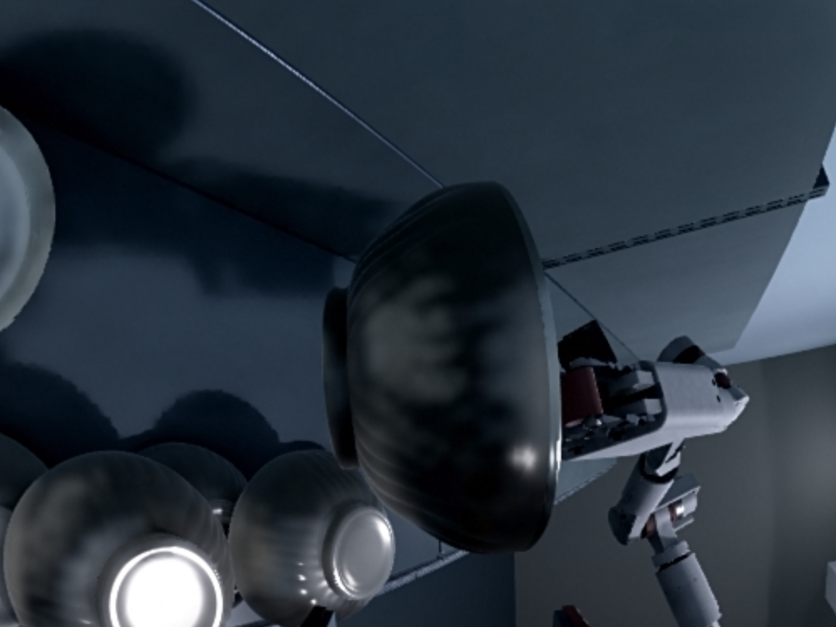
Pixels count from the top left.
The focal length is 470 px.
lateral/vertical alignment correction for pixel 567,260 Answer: 13.2 cm right and 19.7 cm up
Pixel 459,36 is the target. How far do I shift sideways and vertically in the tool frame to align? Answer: 0.7 cm right and 24.3 cm up
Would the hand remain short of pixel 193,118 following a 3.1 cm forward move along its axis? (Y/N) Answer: Y
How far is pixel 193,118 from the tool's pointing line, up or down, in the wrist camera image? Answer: 22.5 cm up
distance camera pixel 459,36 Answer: 19.6 cm
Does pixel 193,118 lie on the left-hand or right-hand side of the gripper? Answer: left
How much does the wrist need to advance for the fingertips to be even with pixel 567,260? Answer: 32.3 cm
